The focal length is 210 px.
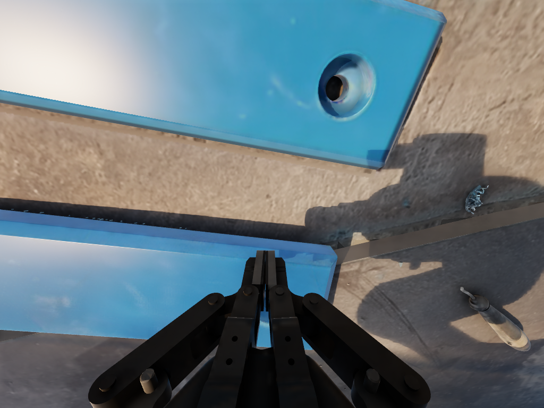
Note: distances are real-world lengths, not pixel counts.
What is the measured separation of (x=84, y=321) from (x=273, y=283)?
7.46 inches

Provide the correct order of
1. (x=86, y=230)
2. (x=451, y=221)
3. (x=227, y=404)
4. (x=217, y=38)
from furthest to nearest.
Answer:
(x=451, y=221) > (x=86, y=230) > (x=217, y=38) > (x=227, y=404)

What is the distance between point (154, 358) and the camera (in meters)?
0.087

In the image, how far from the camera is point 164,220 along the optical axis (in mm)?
221

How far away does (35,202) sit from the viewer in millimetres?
204

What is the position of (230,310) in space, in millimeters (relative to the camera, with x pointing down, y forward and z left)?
(57, 114, 22)

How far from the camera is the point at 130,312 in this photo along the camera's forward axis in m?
0.191

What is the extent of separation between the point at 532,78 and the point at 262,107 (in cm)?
25.4

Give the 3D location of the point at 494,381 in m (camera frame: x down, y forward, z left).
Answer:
(0.283, 0.341, -0.355)

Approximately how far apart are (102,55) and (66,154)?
0.106m

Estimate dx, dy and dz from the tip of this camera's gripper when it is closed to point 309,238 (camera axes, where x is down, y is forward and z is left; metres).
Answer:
(-0.007, 0.083, -0.047)

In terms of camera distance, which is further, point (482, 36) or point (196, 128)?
point (482, 36)

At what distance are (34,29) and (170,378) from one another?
20.7 cm

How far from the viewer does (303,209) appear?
22.8 cm

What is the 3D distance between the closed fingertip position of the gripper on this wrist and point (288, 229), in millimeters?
82

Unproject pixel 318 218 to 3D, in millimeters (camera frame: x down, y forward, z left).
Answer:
(15, 233, -51)

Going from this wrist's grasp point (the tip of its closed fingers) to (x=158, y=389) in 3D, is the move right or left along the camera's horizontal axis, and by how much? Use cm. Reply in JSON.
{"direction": "left", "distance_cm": 4.0}

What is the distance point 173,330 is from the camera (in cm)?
9.8

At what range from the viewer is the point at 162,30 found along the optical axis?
0.430 feet

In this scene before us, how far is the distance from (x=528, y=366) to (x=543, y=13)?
0.473 m

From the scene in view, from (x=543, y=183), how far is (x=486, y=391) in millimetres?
356

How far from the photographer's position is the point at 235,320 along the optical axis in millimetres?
97

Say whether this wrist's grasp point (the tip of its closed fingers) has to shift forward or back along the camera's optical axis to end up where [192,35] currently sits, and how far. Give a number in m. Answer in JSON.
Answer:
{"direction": "back", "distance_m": 0.025}

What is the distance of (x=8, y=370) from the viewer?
0.244 metres

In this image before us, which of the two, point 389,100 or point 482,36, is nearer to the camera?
point 389,100

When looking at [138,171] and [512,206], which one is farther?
[512,206]

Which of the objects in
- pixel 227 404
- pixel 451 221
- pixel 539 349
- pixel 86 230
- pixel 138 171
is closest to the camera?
pixel 227 404
